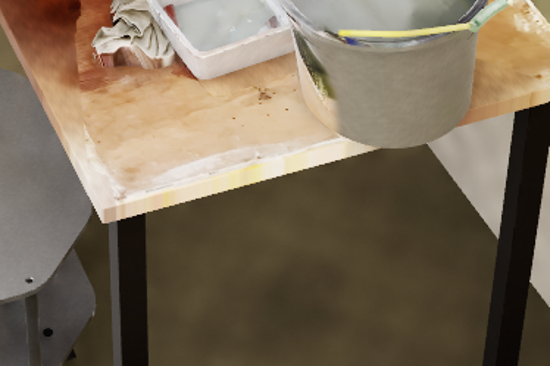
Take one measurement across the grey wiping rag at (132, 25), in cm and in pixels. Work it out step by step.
Actual span: about 9.0 cm
Opposite edges: (94, 37), (154, 19)
Span in the image = sqrt((154 - 94)^2 + (37 - 19)^2) = 63 px
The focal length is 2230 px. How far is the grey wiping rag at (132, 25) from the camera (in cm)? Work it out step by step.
Depth = focal length * actual span / span in the image = 2230 * 9.0 / 63 = 318.6 cm
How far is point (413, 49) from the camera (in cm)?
281.0
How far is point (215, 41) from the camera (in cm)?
309.5
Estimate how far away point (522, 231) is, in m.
3.25
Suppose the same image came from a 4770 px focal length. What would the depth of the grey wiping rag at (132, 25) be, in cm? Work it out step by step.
Depth = focal length * actual span / span in the image = 4770 * 9.0 / 63 = 681.4 cm
